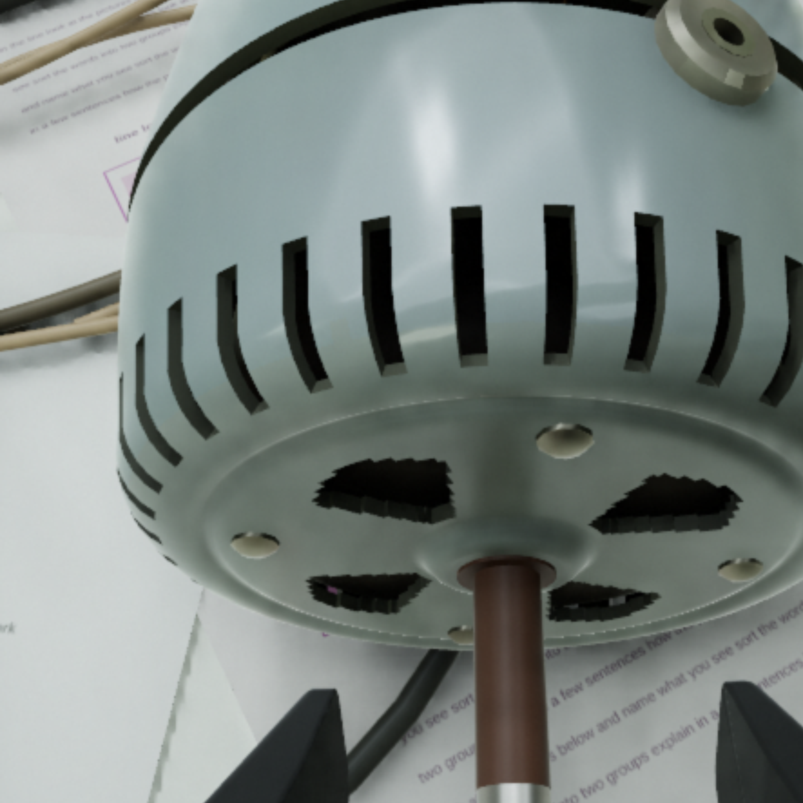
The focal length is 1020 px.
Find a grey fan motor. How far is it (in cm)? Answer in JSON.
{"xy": [374, 238], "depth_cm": 10.8}
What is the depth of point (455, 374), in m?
0.090
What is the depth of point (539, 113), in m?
0.095
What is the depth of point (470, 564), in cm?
11.9
